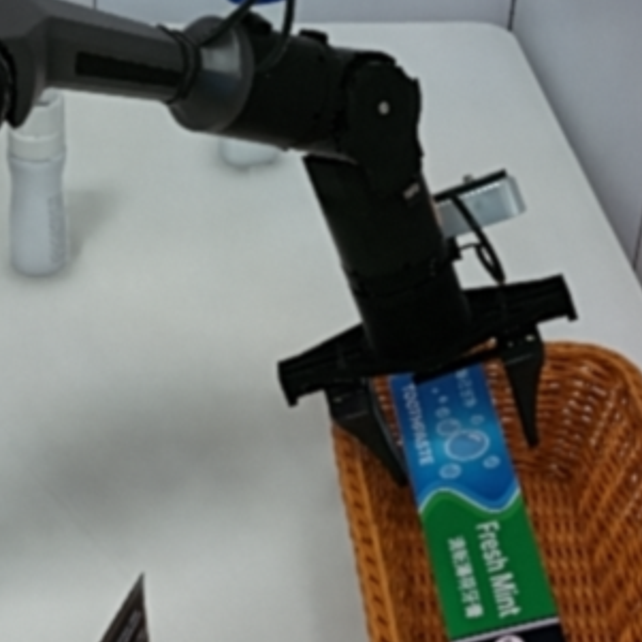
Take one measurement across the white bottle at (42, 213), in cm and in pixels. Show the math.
Physical size ~ 4.2 cm
Endpoints: (8, 214), (65, 213)
Size in the image = sqrt((65 - 8)**2 + (214 - 213)**2) = 57 px
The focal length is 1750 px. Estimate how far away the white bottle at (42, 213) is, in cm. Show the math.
Distance from the camera = focal length * physical size / size in the image = 1750 * 4.2 / 57 = 128.9 cm
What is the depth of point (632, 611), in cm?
98.1
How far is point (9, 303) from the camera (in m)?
1.276
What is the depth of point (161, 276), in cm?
130.9
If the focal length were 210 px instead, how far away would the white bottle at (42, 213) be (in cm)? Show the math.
Distance from the camera = focal length * physical size / size in the image = 210 * 4.2 / 57 = 15.5 cm
